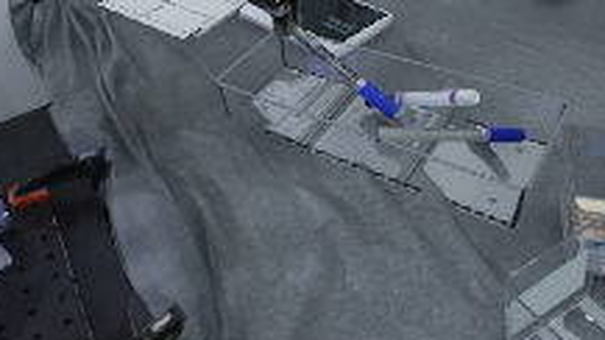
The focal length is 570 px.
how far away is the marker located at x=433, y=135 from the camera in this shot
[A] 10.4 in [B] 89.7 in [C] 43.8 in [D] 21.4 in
[D]
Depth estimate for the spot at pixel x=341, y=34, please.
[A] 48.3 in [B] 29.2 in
[B]
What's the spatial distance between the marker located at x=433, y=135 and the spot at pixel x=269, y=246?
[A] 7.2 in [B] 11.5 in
[A]
